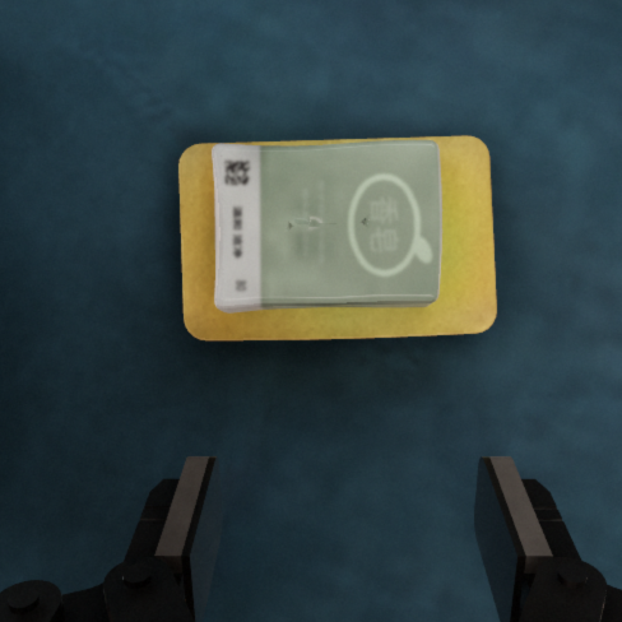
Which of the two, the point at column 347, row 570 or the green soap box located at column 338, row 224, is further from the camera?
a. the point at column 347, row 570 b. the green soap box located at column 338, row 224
a. the point at column 347, row 570
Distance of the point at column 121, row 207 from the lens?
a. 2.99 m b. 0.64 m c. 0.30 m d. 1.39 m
c. 0.30 m
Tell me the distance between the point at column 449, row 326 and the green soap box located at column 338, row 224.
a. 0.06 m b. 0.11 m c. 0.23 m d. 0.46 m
a. 0.06 m
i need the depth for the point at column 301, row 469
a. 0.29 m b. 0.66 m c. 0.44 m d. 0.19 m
a. 0.29 m
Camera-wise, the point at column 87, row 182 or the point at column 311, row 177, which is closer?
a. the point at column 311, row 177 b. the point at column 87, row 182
a. the point at column 311, row 177
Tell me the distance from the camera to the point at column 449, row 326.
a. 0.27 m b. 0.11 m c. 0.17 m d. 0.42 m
a. 0.27 m
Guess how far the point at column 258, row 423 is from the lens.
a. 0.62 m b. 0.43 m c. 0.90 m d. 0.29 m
d. 0.29 m
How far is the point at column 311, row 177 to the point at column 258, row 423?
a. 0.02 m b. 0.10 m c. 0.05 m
b. 0.10 m
